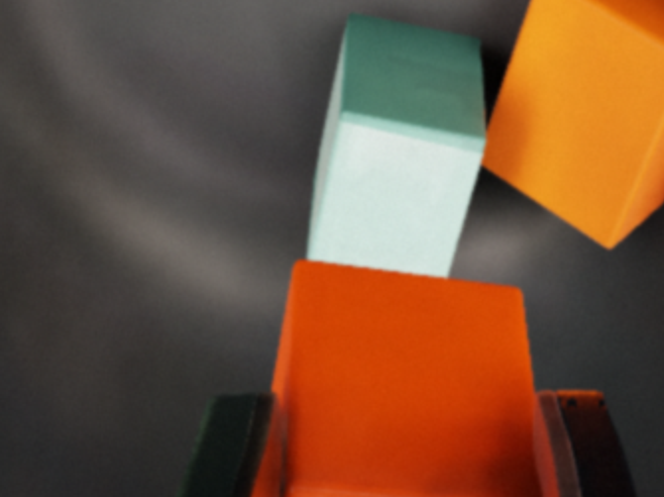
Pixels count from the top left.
the orange-red block at column 452, row 486 distance to camera ... 155 mm.
camera range to the orange block at column 567, row 80 ... 236 mm.
deeper object, pixel column 653, row 117 vs pixel column 52, row 397 ... Pixel column 52, row 397.
pixel column 494, row 121 camera range ... 249 mm.
distance camera to pixel column 264, row 438 ... 150 mm.
depth reading for pixel column 147, row 16 ... 256 mm.
distance between the orange block at column 567, row 80 and the orange-red block at column 452, row 486 ... 98 mm.
depth of pixel column 320, row 222 ... 240 mm.
